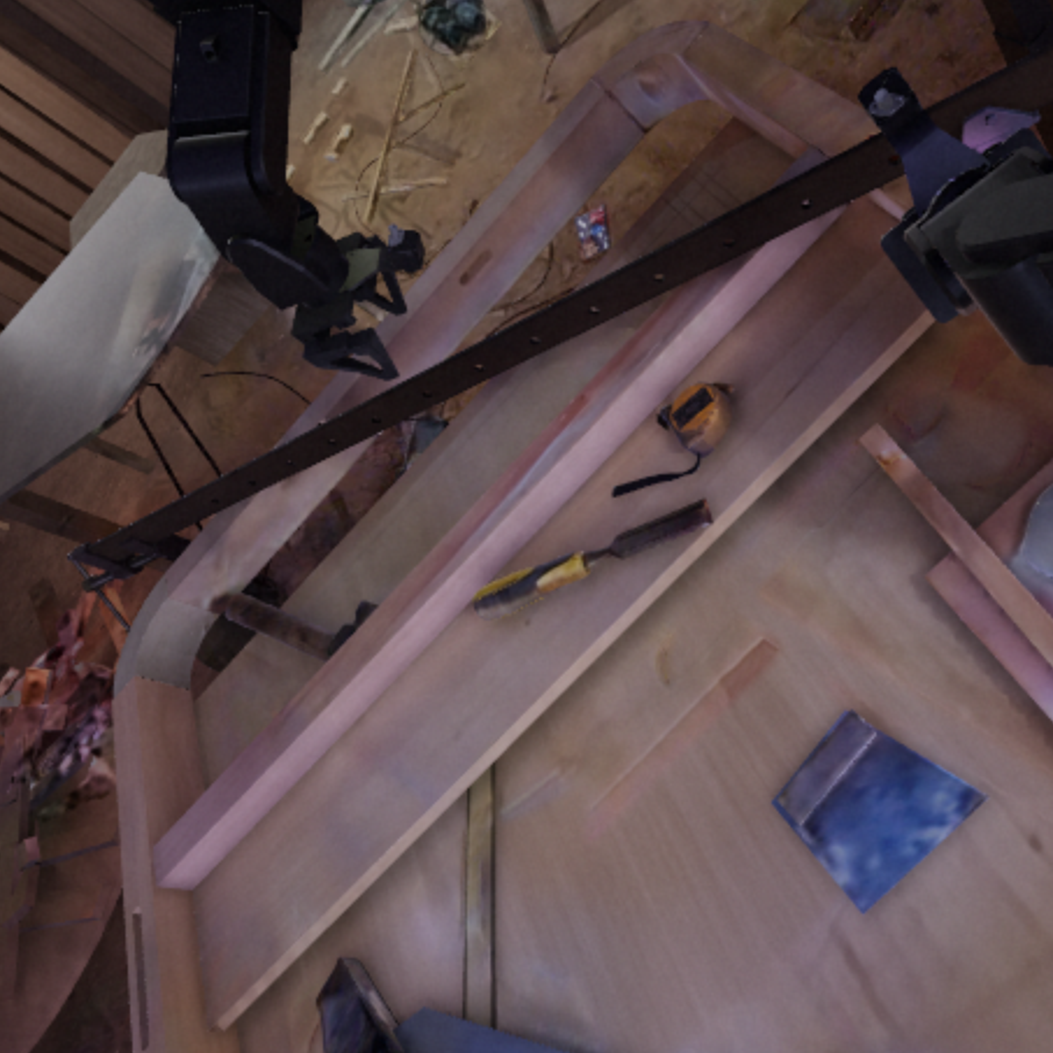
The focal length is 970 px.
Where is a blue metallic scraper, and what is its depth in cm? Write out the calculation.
Position in the image: (847, 803)
Endpoints: (819, 741), (925, 855)
Apparent span = √((925 - 819)² + (855 - 741)²) = 156 px
Actual span ≈ 10.7 cm
Distance = focal length · actual span / apparent span = 970 · 10.7 / 156 = 66.5 cm
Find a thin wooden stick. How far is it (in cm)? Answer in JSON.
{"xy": [993, 570], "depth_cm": 65.7}
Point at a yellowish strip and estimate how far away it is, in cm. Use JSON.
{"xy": [480, 896], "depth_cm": 84.7}
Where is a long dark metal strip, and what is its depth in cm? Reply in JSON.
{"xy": [698, 254], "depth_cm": 86.0}
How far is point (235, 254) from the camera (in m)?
0.792
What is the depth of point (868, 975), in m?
0.631
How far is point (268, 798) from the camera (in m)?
1.014
